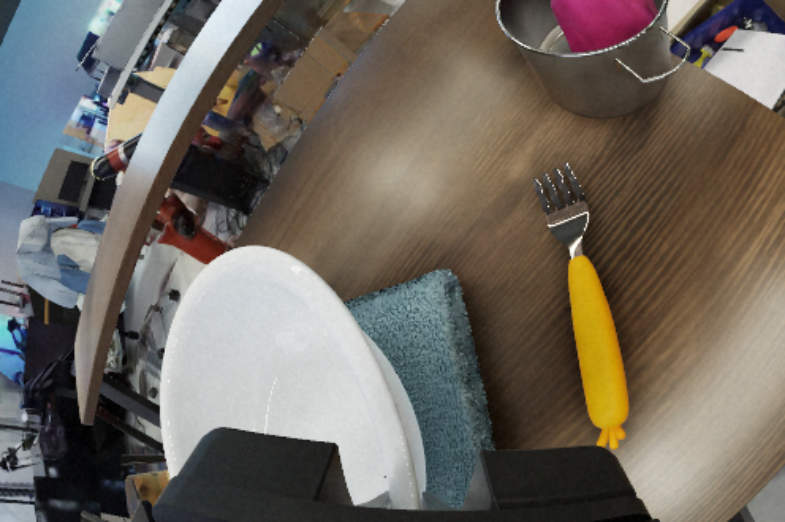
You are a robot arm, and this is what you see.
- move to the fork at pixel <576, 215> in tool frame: 9.0 centimeters right, 9.6 centimeters up, 9.6 centimeters forward
